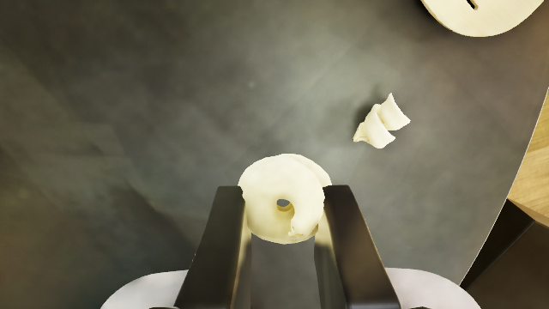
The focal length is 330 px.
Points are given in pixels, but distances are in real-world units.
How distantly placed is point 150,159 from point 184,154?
0.018m

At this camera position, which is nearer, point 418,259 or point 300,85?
point 300,85

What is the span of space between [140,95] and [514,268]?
117.1 centimetres

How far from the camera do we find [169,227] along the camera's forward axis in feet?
0.655

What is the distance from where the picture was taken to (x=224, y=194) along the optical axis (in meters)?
0.070

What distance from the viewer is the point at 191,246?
209 millimetres

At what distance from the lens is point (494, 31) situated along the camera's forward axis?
153mm

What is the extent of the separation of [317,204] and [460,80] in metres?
0.155

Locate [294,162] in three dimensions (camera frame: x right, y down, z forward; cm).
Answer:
(0.4, 0.2, 6.4)

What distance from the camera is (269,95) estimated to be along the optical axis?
0.554 ft

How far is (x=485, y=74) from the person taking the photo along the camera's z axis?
6.94 inches

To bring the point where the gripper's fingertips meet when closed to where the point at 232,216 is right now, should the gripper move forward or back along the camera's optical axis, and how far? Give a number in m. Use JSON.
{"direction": "back", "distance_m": 0.018}

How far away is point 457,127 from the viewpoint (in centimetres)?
19.0

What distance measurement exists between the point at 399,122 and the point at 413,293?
0.428 ft

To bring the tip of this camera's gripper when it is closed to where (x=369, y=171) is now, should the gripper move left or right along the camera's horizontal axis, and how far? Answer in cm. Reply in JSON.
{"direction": "right", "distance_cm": 5.5}

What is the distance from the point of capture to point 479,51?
170mm

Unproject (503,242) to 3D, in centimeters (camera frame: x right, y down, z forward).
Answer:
(65.8, 25.2, 93.8)

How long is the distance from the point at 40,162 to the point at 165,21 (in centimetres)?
10.1

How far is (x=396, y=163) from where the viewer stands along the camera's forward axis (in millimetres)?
197

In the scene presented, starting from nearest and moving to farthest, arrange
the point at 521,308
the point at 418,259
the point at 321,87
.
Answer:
the point at 321,87
the point at 418,259
the point at 521,308

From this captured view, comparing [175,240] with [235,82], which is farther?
[175,240]

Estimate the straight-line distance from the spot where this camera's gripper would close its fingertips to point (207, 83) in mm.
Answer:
104

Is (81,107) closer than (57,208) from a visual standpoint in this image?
Yes

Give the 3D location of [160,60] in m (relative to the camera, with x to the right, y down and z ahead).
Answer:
(-0.054, -0.045, 0.155)

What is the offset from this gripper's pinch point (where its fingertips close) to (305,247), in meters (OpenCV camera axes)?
(0.019, 0.046, 0.140)

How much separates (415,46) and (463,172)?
9.0 centimetres

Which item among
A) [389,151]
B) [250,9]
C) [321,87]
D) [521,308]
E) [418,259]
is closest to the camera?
[250,9]
